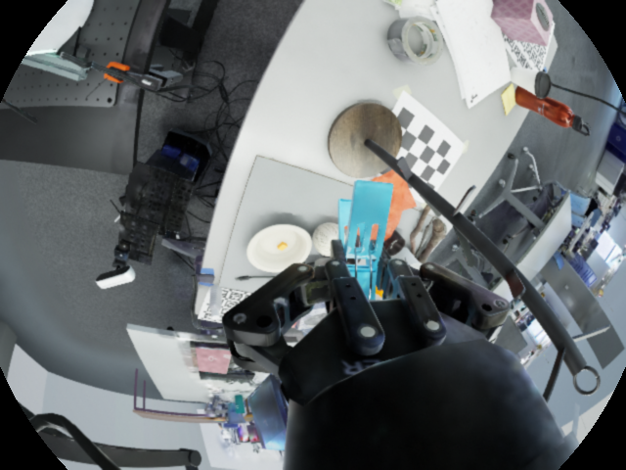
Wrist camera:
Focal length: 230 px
i need the depth for the thick brown wooden stick at (440,235)
No need to be exact. Answer: roughly 0.68 metres
What depth would a depth sensor at the camera report for the white paper sheets at (466,39)? No need to be exact. Answer: roughly 0.32 metres
Report the depth value at the red notebook at (213,356). No need to be exact. Answer: roughly 0.86 metres
Tell me if the stand at (363,155) is nearer to the camera than 1 metre. Reply YES or NO. Answer: YES
